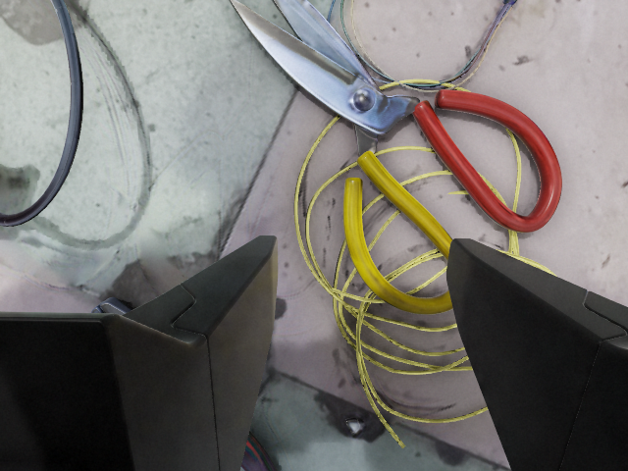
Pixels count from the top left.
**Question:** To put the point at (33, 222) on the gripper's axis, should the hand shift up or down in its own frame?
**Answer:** down

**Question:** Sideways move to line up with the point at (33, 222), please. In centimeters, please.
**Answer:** left: 16.0 cm

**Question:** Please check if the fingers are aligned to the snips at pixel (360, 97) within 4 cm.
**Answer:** yes

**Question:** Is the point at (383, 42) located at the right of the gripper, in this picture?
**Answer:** yes

